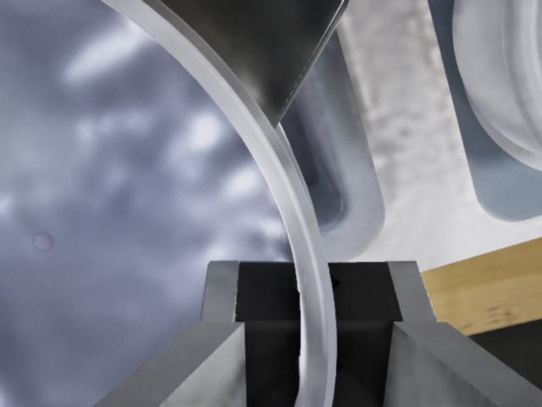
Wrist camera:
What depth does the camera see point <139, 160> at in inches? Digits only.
5.6

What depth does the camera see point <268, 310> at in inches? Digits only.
3.7

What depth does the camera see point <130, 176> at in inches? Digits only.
5.6

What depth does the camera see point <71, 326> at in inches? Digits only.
6.0

